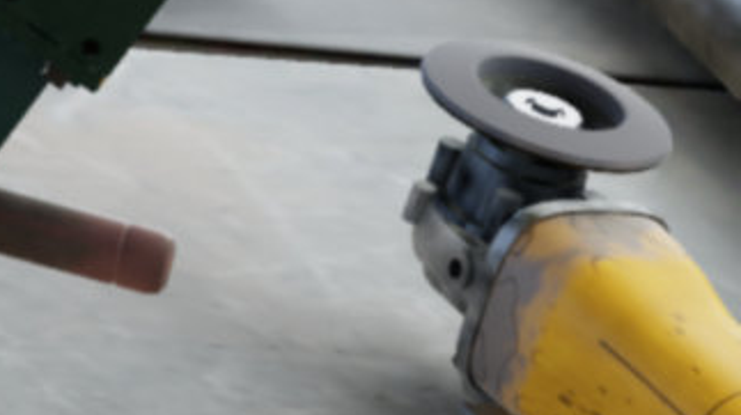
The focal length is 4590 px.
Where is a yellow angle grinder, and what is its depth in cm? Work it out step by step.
Pixel: (498, 205)
Edges: (456, 368), (706, 279)
Size in pixels = sqrt((706 - 456)^2 + (368 - 279)^2) = 265 px
Physical size: about 9.4 cm
Distance = focal length * physical size / size in pixels = 4590 * 9.4 / 265 = 162.8 cm
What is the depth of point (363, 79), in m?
1.953
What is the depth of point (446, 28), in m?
2.034
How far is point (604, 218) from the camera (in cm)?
159.8
